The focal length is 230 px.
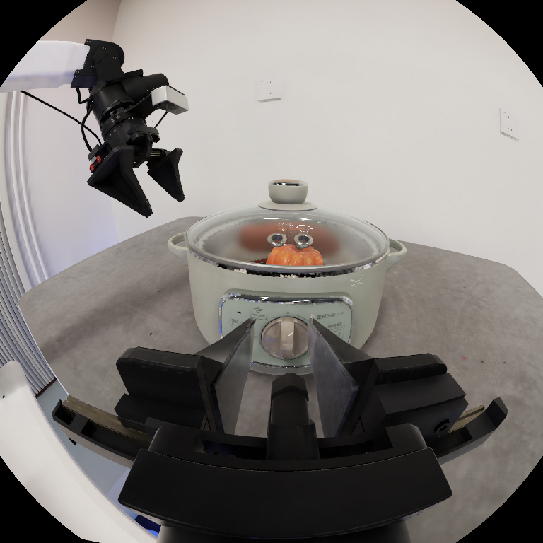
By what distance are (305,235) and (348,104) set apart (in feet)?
2.116

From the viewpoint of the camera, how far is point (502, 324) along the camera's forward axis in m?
0.261

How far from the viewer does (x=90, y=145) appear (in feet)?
2.870

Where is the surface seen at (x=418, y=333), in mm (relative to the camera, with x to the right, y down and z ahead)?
(219, 92, 280)

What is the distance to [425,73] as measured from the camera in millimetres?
387

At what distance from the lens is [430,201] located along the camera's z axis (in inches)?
22.65

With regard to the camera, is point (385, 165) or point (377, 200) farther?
point (377, 200)

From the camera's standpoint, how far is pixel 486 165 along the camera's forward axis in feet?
1.422

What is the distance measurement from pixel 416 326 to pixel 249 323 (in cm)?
30.1

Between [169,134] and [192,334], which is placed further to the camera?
[169,134]

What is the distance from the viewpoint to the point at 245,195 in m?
0.811

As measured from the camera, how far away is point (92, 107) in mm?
171

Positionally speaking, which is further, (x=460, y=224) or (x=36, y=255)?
(x=36, y=255)

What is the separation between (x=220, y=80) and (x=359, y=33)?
1.757ft

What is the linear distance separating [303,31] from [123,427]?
0.968 m

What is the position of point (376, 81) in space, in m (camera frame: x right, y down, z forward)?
(0.325, -0.588, 0.471)

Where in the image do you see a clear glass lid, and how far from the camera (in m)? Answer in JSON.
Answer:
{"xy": [329, 235], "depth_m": 0.189}

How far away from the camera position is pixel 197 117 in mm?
730
